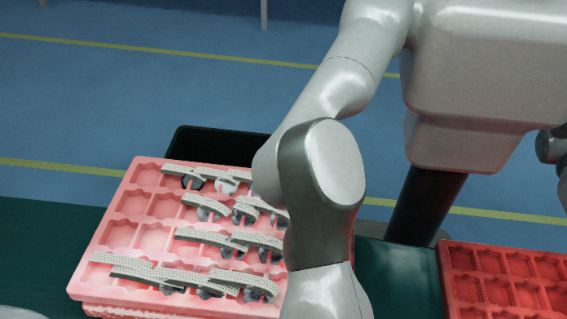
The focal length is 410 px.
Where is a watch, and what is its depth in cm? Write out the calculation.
Pixel: (129, 265)
Opposite edges: (91, 256), (186, 288)
Apparent span = √((186 − 91)² + (288 − 256)²) = 100 px
Real span ≈ 19.3 cm
Depth = focal length × real span / apparent span = 410 × 19.3 / 100 = 79.1 cm
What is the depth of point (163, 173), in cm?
91.5
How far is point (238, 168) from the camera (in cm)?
93.9
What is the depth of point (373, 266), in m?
0.947
